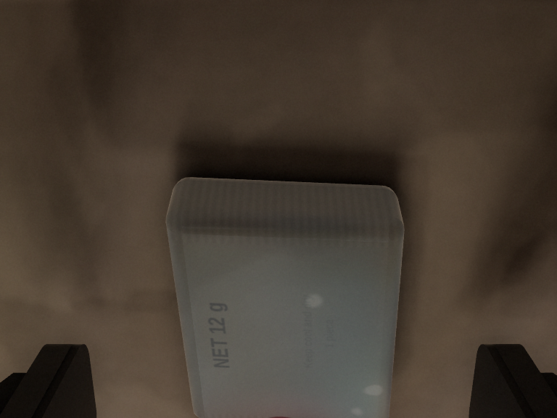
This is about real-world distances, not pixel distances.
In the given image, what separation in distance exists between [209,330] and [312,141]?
0.131 feet

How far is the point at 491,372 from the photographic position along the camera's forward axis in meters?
0.11

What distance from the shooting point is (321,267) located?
107 millimetres

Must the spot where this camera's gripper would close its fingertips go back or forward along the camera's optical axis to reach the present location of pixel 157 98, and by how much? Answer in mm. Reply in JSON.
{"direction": "back", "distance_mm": 18}

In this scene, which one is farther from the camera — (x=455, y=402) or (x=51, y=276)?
(x=455, y=402)

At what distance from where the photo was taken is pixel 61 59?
10.0cm

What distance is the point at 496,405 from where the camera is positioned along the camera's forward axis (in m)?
0.11

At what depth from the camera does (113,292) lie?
13.1cm

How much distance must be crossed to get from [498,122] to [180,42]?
54mm

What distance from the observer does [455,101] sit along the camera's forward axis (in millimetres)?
103

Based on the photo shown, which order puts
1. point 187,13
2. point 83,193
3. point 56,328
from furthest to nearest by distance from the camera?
point 56,328, point 83,193, point 187,13

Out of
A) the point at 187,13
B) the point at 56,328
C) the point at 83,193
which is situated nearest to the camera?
the point at 187,13

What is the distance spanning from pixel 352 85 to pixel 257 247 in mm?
31

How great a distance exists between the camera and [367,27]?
0.10 m

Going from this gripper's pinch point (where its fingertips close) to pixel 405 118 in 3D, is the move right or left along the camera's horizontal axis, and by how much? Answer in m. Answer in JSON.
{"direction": "right", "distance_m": 0.020}

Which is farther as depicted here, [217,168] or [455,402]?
[455,402]

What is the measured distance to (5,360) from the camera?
0.14 m

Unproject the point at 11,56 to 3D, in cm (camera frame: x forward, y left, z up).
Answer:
(9.9, 4.2, 2.4)

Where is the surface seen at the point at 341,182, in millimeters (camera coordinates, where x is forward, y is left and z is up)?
(113, -11, 5)

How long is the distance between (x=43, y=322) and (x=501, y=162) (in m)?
0.10

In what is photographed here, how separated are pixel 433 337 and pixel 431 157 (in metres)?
0.05

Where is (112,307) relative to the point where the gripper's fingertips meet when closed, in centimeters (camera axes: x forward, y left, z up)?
(1.2, 3.6, 1.2)

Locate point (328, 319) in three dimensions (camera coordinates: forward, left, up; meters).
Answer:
(0.115, -0.009, -0.020)

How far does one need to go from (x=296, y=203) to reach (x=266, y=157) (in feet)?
0.04

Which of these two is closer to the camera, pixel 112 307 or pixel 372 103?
pixel 372 103

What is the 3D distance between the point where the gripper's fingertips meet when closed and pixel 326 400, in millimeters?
14

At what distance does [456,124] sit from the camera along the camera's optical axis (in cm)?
10.6
